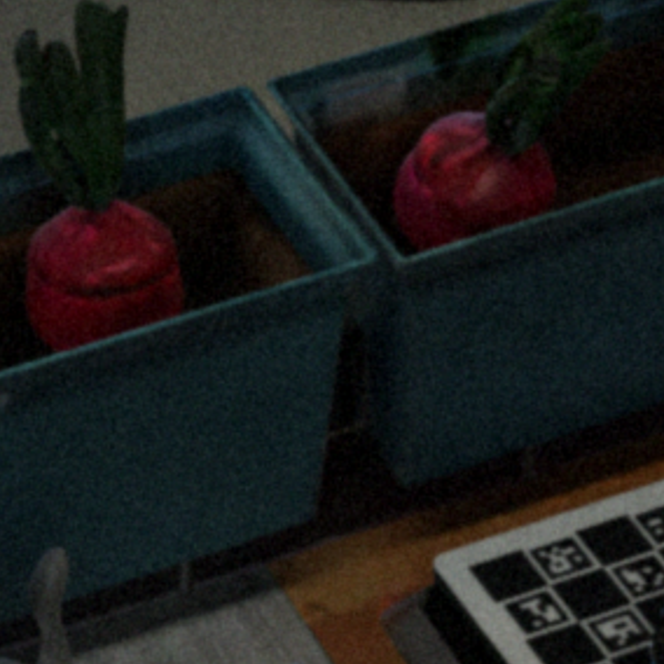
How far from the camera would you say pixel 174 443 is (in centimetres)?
147.9

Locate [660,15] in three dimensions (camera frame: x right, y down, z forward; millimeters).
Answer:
(112, -108, 1576)

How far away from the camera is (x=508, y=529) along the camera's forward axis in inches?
63.22

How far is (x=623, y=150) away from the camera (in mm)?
1595

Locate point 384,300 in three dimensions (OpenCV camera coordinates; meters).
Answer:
(0.017, -0.010, 1.504)

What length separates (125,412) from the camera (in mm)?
1458

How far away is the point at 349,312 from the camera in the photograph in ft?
5.06

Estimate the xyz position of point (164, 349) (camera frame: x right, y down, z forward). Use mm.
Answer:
(-52, 5, 1447)

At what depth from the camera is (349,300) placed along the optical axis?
5.042ft

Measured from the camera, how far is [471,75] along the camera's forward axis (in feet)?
5.09

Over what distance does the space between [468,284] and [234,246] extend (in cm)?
9.1

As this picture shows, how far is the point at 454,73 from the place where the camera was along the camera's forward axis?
1.55 metres

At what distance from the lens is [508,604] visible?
4.989 ft
